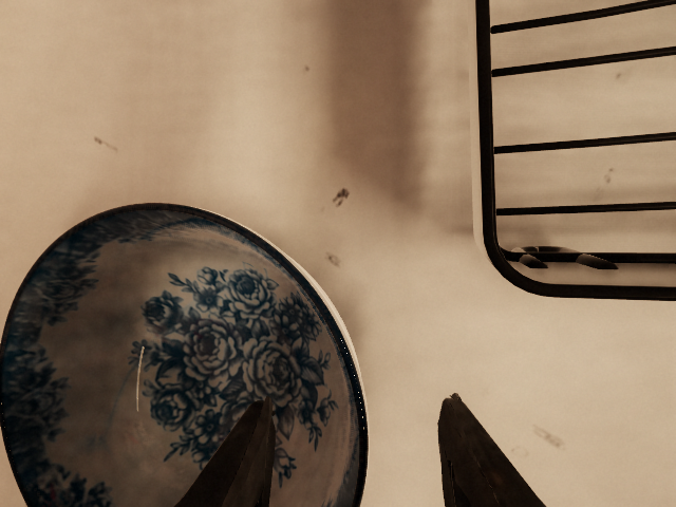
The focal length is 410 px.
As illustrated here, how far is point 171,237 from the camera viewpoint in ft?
0.424

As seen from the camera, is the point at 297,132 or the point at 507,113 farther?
the point at 297,132

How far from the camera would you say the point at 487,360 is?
142mm

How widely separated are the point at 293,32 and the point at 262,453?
0.143 meters

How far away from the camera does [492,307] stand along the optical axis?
0.462 feet

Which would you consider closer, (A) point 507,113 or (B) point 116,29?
(A) point 507,113

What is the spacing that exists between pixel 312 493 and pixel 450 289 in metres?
0.080

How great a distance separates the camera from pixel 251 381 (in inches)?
6.22

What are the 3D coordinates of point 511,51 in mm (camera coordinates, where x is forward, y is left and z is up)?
(135, -57, 66)

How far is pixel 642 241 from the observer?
0.418 ft

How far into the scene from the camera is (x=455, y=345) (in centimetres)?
14.5

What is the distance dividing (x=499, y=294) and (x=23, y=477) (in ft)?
0.536

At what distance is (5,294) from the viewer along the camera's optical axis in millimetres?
204

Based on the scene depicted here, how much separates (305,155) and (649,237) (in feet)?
0.382

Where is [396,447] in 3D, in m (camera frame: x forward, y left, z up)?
(0.153, -0.022, -0.072)

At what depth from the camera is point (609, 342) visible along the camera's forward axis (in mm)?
131
